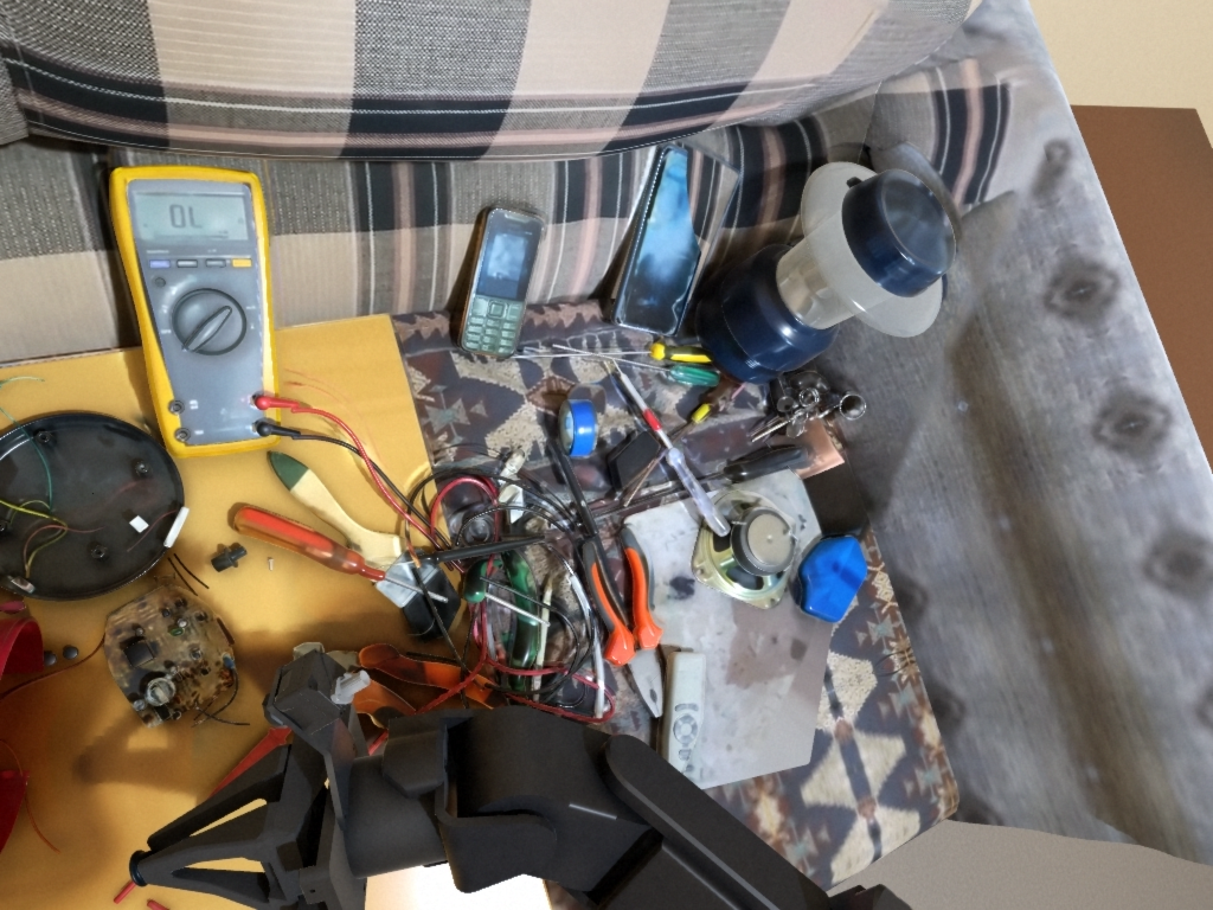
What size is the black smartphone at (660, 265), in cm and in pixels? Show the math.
True span ~ 13.8 cm
Opposite edges: (643, 330), (685, 178)
Span in pixels = sqrt((685 - 643)**2 + (330 - 178)**2) = 158 px
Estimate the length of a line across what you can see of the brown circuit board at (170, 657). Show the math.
True span ~ 8.1 cm
Opposite edges: (158, 587), (181, 713)
Span in pixels = sqrt((181 - 158)**2 + (713 - 587)**2) = 128 px
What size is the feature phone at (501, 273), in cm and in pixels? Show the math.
True span ~ 12.0 cm
Opposite edges: (483, 355), (517, 209)
Span in pixels = sqrt((517 - 483)**2 + (355 - 209)**2) = 150 px
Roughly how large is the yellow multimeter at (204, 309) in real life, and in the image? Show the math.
True span ~ 18.2 cm
Opposite edges: (179, 164), (230, 453)
Span in pixels = sqrt((230 - 179)**2 + (453 - 164)**2) = 293 px
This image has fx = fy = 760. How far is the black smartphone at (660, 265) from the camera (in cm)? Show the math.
Depth = focal length * true span / span in pixels = 760 * 13.8 / 158 = 66.4 cm
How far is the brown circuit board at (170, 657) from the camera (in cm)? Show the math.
Depth = focal length * true span / span in pixels = 760 * 8.1 / 128 = 48.1 cm
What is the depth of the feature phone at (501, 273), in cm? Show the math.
Depth = focal length * true span / span in pixels = 760 * 12.0 / 150 = 60.8 cm
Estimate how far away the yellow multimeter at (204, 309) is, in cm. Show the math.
Depth = focal length * true span / span in pixels = 760 * 18.2 / 293 = 47.2 cm
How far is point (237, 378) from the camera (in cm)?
50.2
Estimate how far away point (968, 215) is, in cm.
64.1
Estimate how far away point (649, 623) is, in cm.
63.3
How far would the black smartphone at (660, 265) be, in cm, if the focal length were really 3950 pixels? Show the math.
Depth = focal length * true span / span in pixels = 3950 * 13.8 / 158 = 345.0 cm
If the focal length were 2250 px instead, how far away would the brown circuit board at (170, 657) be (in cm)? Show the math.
Depth = focal length * true span / span in pixels = 2250 * 8.1 / 128 = 142.4 cm
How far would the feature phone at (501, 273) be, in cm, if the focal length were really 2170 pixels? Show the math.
Depth = focal length * true span / span in pixels = 2170 * 12.0 / 150 = 173.6 cm
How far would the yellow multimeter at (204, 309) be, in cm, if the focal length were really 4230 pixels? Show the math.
Depth = focal length * true span / span in pixels = 4230 * 18.2 / 293 = 262.8 cm
